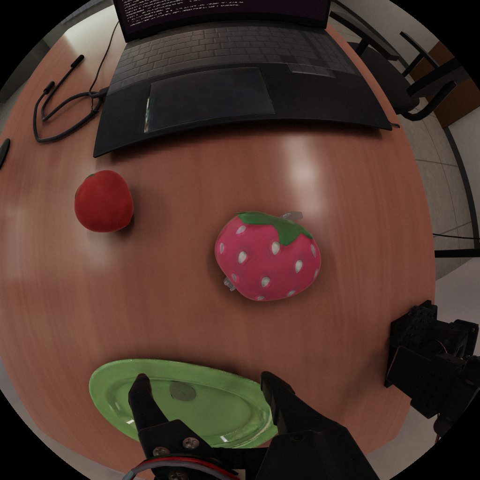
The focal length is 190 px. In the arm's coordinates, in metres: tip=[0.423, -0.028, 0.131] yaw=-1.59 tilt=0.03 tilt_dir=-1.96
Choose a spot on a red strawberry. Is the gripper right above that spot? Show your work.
Red strawberry: at (114, 203)
Going straight down, the gripper lands at: (237, 345)
Offset right in the picture: about -0.092 m
Offset up in the picture: about 0.117 m
Picture right, in the arm's axes = (cos(yaw), sin(yaw)) = (cos(-1.59), sin(-1.59)) = (-0.019, -1.000)
Picture up, in the arm's axes = (-sin(yaw), cos(yaw)) = (1.000, -0.019)
Move = offset right * picture right + offset up * picture up = -0.092 * (-0.019, -1.000) + 0.117 * (1.000, -0.019) = (0.119, 0.090) m
Target = tip + move = (0.423, -0.028) + (0.119, 0.090) = (0.542, 0.062) m
Length of the move = sqrt(0.119^2 + 0.090^2) = 0.149 m
Lined up (within 0.02 m)? 0.149 >= 0.02, so no
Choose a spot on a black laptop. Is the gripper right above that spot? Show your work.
Black laptop: at (191, 63)
Going straight down, the gripper lands at: (237, 345)
Offset right in the picture: about -0.054 m
Offset up in the picture: about 0.294 m
Picture right, in the arm's axes = (cos(yaw), sin(yaw)) = (cos(-1.59), sin(-1.59)) = (-0.019, -1.000)
Picture up, in the arm's axes = (-sin(yaw), cos(yaw)) = (1.000, -0.019)
Move = offset right * picture right + offset up * picture up = -0.054 * (-0.019, -1.000) + 0.294 * (1.000, -0.019) = (0.295, 0.048) m
Target = tip + move = (0.423, -0.028) + (0.295, 0.048) = (0.718, 0.020) m
Length of the move = sqrt(0.295^2 + 0.048^2) = 0.299 m
Lined up (within 0.02 m)? 0.299 >= 0.02, so no
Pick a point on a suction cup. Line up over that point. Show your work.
Suction cup: at (176, 387)
Going straight down, the gripper lands at: (237, 345)
Offset right in the picture: about -0.059 m
Offset up in the picture: about -0.050 m
Picture right, in the arm's axes = (cos(yaw), sin(yaw)) = (cos(-1.59), sin(-1.59)) = (-0.019, -1.000)
Picture up, in the arm's axes = (-sin(yaw), cos(yaw)) = (1.000, -0.019)
Move = offset right * picture right + offset up * picture up = -0.059 * (-0.019, -1.000) + (-0.050) * (1.000, -0.019) = (-0.049, 0.060) m
Target = tip + move = (0.423, -0.028) + (-0.049, 0.060) = (0.374, 0.032) m
Length of the move = sqrt((-0.049)^2 + 0.060^2) = 0.077 m
Lined up before moving (within 0.02 m)? 0.077 >= 0.02, so no
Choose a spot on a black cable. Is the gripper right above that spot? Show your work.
Black cable: at (52, 138)
Going straight down, the gripper lands at: (237, 345)
Offset right in the picture: about -0.267 m
Offset up in the picture: about 0.236 m
Picture right, in the arm's axes = (cos(yaw), sin(yaw)) = (cos(-1.59), sin(-1.59)) = (-0.019, -1.000)
Picture up, in the arm's axes = (-sin(yaw), cos(yaw)) = (1.000, -0.019)
Move = offset right * picture right + offset up * picture up = -0.267 * (-0.019, -1.000) + 0.236 * (1.000, -0.019) = (0.241, 0.263) m
Target = tip + move = (0.423, -0.028) + (0.241, 0.263) = (0.664, 0.235) m
Length of the move = sqrt(0.241^2 + 0.263^2) = 0.357 m
Lined up (within 0.02 m)? 0.357 >= 0.02, so no
